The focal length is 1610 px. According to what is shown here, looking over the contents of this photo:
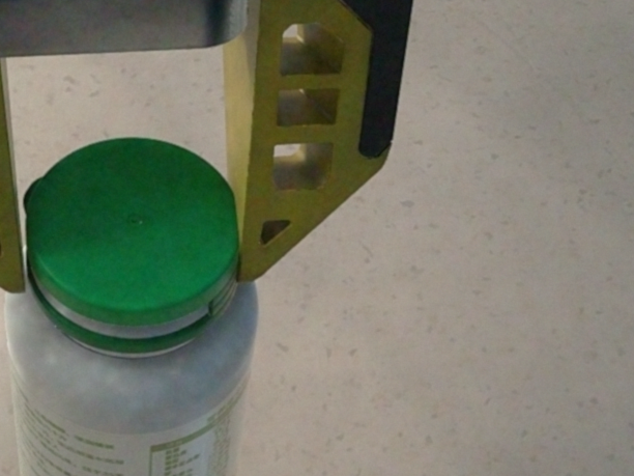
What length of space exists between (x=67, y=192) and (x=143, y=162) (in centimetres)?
1.6

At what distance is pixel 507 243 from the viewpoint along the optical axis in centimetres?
53.2

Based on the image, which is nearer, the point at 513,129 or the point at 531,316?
the point at 531,316

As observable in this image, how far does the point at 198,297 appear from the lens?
286 millimetres

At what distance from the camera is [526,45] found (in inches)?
23.21

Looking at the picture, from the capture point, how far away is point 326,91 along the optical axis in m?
0.286

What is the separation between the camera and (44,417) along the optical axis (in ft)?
1.028

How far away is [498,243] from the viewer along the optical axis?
0.532 meters

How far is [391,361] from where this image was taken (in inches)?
19.65

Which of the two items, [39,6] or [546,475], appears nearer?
[39,6]

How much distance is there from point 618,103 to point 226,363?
307 millimetres

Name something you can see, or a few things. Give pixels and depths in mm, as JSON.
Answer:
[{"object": "white pill bottle", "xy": [165, 411], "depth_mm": 302}]

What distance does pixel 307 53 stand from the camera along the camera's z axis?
295mm

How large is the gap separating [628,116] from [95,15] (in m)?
0.402

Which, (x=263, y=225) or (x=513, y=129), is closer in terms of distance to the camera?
(x=263, y=225)

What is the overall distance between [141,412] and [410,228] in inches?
9.54

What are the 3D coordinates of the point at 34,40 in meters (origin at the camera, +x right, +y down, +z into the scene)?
(-0.035, -0.024, 0.197)

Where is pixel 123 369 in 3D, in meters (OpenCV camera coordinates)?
(-0.036, 0.024, 0.297)
